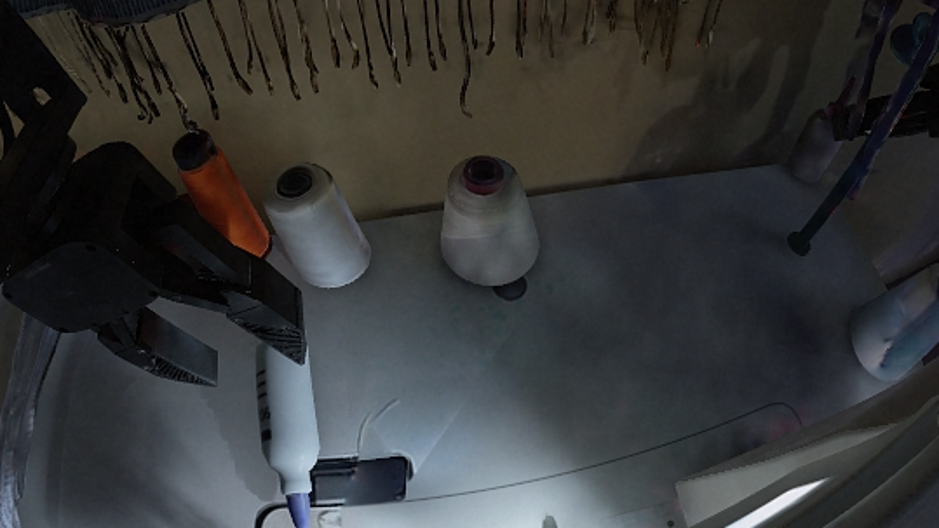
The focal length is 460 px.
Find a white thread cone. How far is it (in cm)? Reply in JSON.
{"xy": [490, 230], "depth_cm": 31.2}
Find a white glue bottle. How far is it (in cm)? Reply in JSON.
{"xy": [288, 427], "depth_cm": 25.5}
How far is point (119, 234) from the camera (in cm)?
13.8
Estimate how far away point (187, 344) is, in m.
0.248
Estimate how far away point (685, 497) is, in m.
0.230
